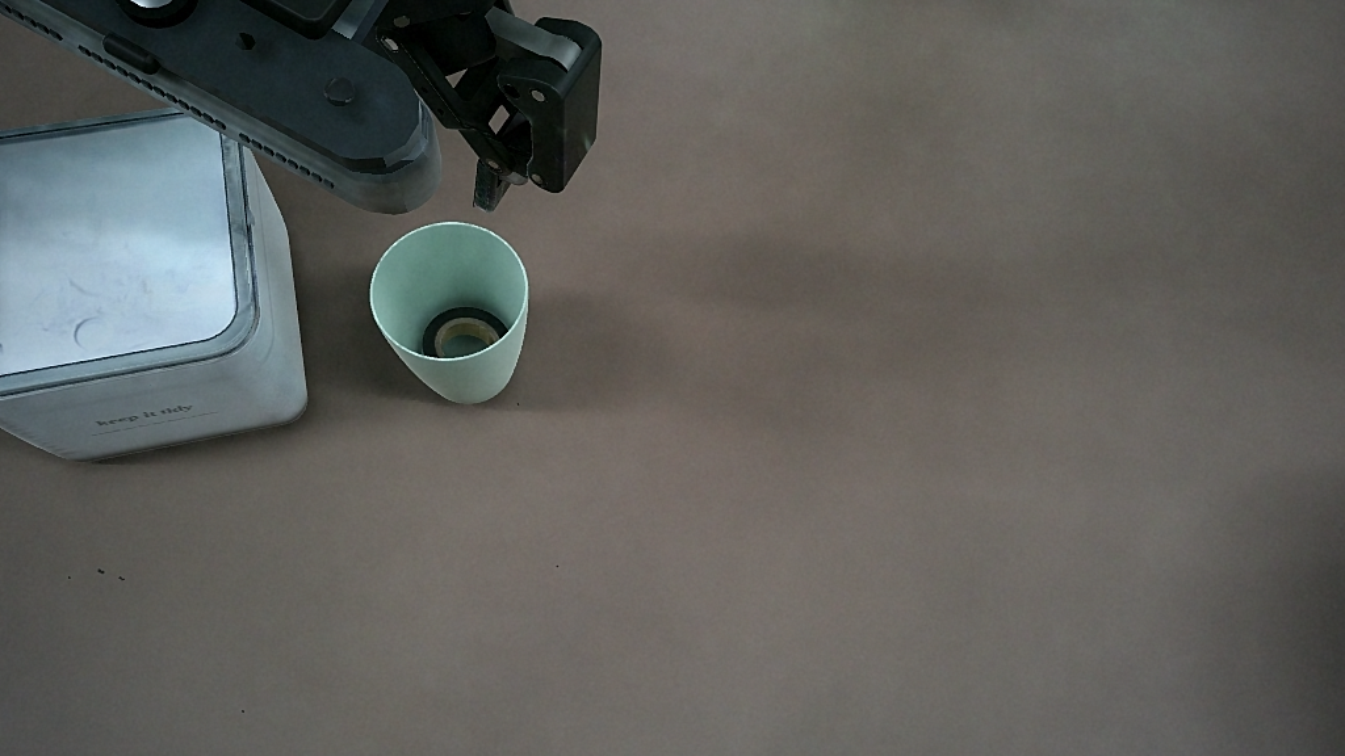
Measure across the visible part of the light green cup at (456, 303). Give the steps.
Real span ≈ 9.2 cm
Edges: (395, 242), (516, 363)
Span in the image = √((516 - 395)² + (363 - 242)²) = 171 px
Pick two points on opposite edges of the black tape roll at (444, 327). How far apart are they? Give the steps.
Real span ≈ 4.6 cm
Edges: (423, 340), (498, 320)
Span in the image = √((498 - 423)² + (340 - 320)²) = 78 px
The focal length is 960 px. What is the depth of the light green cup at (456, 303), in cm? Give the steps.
Depth = focal length · real span / span in the image = 960 · 9.2 / 171 = 51.6 cm
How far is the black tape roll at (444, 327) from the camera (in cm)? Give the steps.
Depth = focal length · real span / span in the image = 960 · 4.6 / 78 = 56.6 cm
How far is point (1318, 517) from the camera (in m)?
0.61
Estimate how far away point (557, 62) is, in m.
0.29
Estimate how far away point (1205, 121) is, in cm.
72.2
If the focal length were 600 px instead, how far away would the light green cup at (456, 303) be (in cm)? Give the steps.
Depth = focal length · real span / span in the image = 600 · 9.2 / 171 = 32.3 cm
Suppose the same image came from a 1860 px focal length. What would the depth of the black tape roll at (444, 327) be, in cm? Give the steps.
Depth = focal length · real span / span in the image = 1860 · 4.6 / 78 = 109.7 cm
